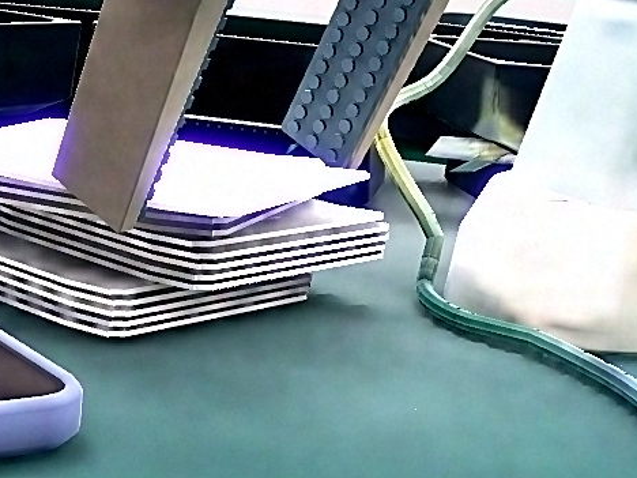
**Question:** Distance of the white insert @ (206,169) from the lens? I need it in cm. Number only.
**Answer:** 32.6

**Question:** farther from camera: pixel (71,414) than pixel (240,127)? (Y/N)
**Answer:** N

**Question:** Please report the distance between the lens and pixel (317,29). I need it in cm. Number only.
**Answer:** 53.9

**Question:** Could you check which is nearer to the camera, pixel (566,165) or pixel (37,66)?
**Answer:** pixel (566,165)

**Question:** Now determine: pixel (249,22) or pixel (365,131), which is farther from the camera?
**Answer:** pixel (249,22)

